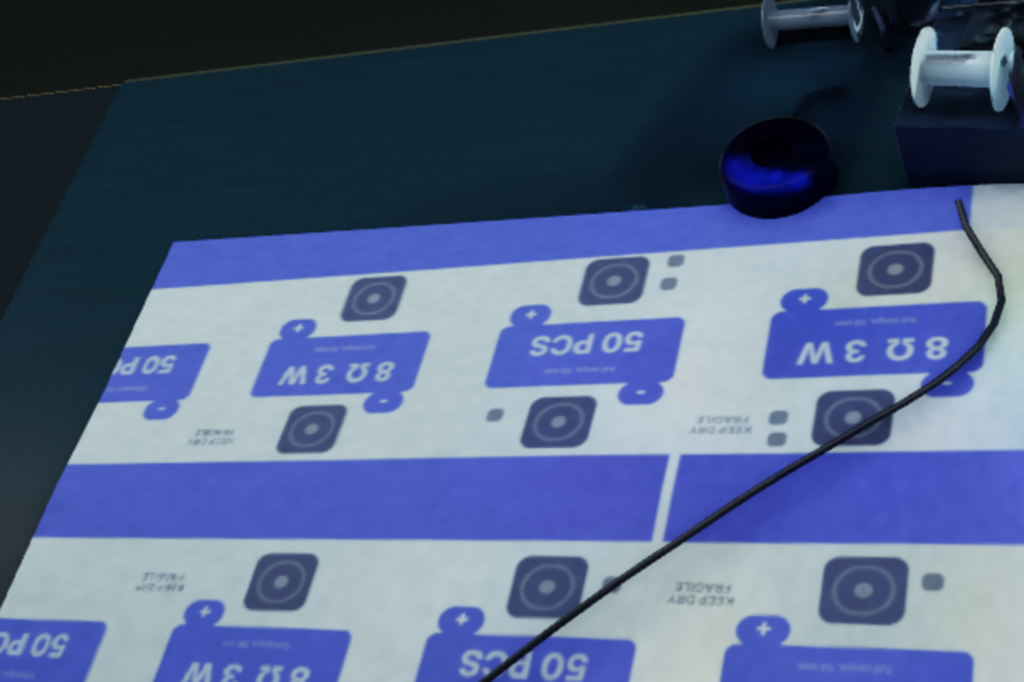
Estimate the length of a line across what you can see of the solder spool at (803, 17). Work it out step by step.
True size: about 9.8 cm
Endpoints: (761, 21), (861, 13)
Size in pixels = sqrt((861 - 761)^2 + (21 - 13)^2) = 100 px
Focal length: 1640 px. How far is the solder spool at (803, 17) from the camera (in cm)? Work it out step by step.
Depth = focal length * true size / size in pixels = 1640 * 9.8 / 100 = 160.7 cm
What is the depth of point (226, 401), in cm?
163.6
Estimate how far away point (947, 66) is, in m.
1.384
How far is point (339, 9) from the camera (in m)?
3.365
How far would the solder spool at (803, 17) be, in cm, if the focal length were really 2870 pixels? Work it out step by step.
Depth = focal length * true size / size in pixels = 2870 * 9.8 / 100 = 281.3 cm
